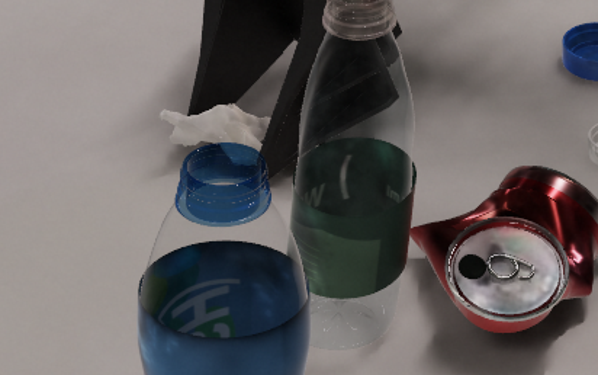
What's the range from the camera to the plastic bottle at pixel (196, 358) in metres? 1.57 m
does the crushed red soda can at pixel (520, 246) exceed 3 m in distance from the camera no
How far away from the viewer does the spot at (417, 64) sit in metres? 2.03 m
Give me the depth of the spot at (9, 96). (in metres) 2.00 m
From where this photo was taken, how far away is the spot at (251, 122) in metres? 1.95 m
